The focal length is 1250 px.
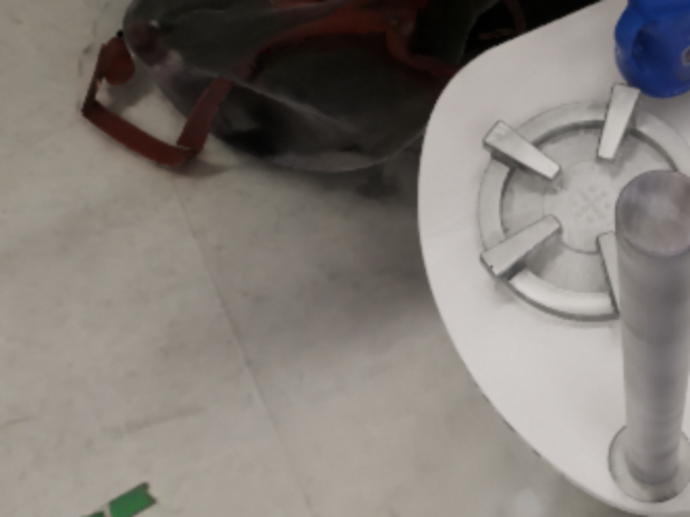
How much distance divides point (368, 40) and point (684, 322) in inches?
26.55

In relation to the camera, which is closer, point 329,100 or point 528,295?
point 528,295

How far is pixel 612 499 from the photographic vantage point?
0.65 metres

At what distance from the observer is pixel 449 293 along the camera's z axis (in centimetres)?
70.4

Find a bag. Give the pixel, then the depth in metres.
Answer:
[269,28], 1.103 metres

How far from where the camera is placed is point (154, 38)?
121.1cm

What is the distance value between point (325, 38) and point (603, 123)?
0.40m

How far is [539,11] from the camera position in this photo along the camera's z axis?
122.4 centimetres

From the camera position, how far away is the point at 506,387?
678 mm

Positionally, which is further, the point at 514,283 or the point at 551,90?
the point at 551,90

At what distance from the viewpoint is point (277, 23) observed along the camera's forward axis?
1101 millimetres

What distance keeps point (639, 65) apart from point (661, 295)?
1.180 ft

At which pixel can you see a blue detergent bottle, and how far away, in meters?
[651, 59], 0.678 meters

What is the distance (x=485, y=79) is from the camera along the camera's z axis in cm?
74.6

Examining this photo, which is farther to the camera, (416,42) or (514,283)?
(416,42)

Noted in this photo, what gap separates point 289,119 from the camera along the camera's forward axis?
1.17 meters

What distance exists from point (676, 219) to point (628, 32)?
0.35m

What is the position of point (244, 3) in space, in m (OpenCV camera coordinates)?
(-0.095, -0.243, 1.195)

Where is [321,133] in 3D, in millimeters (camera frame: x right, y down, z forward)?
(-22, -114, 1145)
